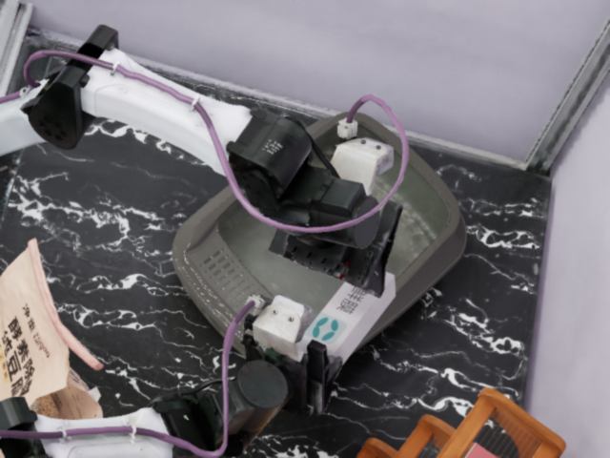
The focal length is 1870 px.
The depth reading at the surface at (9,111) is 2.11 m.
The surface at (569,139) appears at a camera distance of 2.58 m.
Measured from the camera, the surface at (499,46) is 2.44 m away.
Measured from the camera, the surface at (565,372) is 2.30 m away.
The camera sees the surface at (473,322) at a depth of 2.45 m.
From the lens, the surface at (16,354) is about 2.09 m away.
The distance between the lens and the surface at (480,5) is 2.38 m.
